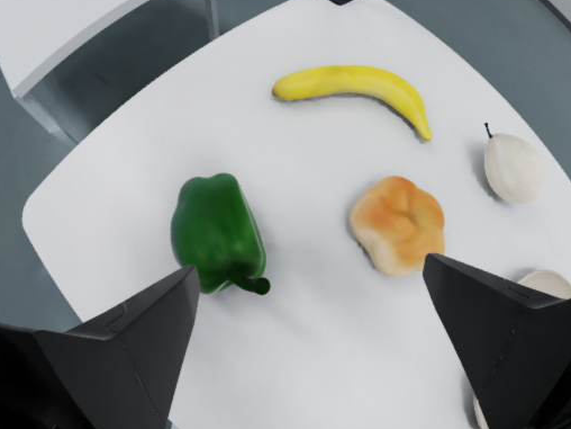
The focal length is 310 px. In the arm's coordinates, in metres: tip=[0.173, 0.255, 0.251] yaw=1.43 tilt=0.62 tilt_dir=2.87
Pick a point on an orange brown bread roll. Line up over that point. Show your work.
Orange brown bread roll: at (415, 215)
Going straight down, the gripper lands at: (281, 290)
Error right in the image ≈ 0.119 m
Error up in the image ≈ 0.057 m
Image right, in the arm's axes = (cos(yaw), sin(yaw)) = (cos(1.43), sin(1.43)) = (0.140, 0.990)
Image up, in the arm's axes = (-sin(yaw), cos(yaw)) = (-0.990, 0.140)
Move = error right * image right + error up * image up = 0.119 * (0.140, 0.990) + 0.057 * (-0.990, 0.140) = (-0.040, 0.126) m
New position = tip + move = (0.173, 0.255) + (-0.040, 0.126) = (0.133, 0.381) m
Length of the move = sqrt((-0.040)^2 + 0.126^2) = 0.132 m
Lined up before the move (within 0.02 m)? 0.132 >= 0.02, so no
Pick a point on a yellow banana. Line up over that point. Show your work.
Yellow banana: at (404, 101)
Going straight down, the gripper lands at: (281, 290)
Error right in the image ≈ 0.141 m
Error up in the image ≈ 0.193 m
Image right, in the arm's axes = (cos(yaw), sin(yaw)) = (cos(1.43), sin(1.43)) = (0.140, 0.990)
Image up, in the arm's axes = (-sin(yaw), cos(yaw)) = (-0.990, 0.140)
Move = error right * image right + error up * image up = 0.141 * (0.140, 0.990) + 0.193 * (-0.990, 0.140) = (-0.171, 0.167) m
New position = tip + move = (0.173, 0.255) + (-0.171, 0.167) = (0.002, 0.422) m
Length of the move = sqrt((-0.171)^2 + 0.167^2) = 0.239 m
Lined up before the move (within 0.02 m)? 0.239 >= 0.02, so no
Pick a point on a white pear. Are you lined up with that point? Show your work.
White pear: at (508, 161)
Going straight down, the gripper lands at: (281, 290)
Error right in the image ≈ 0.242 m
Error up in the image ≈ 0.112 m
Image right, in the arm's axes = (cos(yaw), sin(yaw)) = (cos(1.43), sin(1.43)) = (0.140, 0.990)
Image up, in the arm's axes = (-sin(yaw), cos(yaw)) = (-0.990, 0.140)
Move = error right * image right + error up * image up = 0.242 * (0.140, 0.990) + 0.112 * (-0.990, 0.140) = (-0.077, 0.255) m
New position = tip + move = (0.173, 0.255) + (-0.077, 0.255) = (0.096, 0.510) m
Length of the move = sqrt((-0.077)^2 + 0.255^2) = 0.266 m
Lined up (within 0.02 m)? 0.266 >= 0.02, so no
